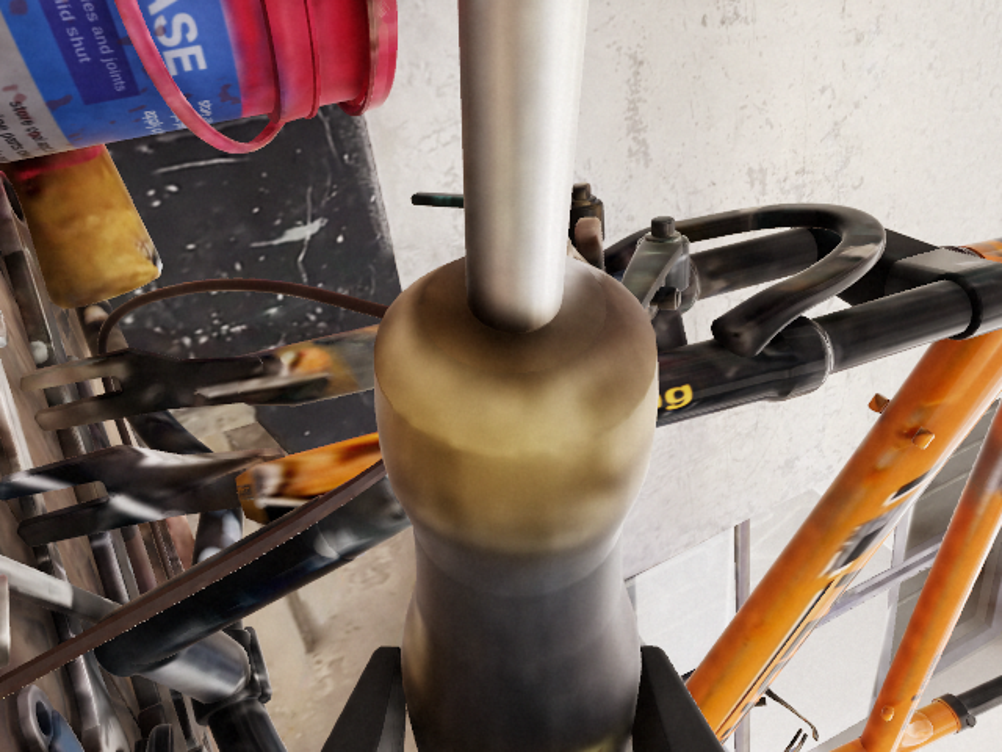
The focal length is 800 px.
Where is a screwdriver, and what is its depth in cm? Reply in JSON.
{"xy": [526, 644], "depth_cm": 8.0}
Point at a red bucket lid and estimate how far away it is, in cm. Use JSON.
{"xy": [379, 21], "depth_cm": 34.8}
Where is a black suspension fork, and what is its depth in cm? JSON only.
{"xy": [955, 304], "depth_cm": 37.2}
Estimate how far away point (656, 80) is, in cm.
74.3
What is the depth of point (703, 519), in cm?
102.4
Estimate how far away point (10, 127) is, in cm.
34.1
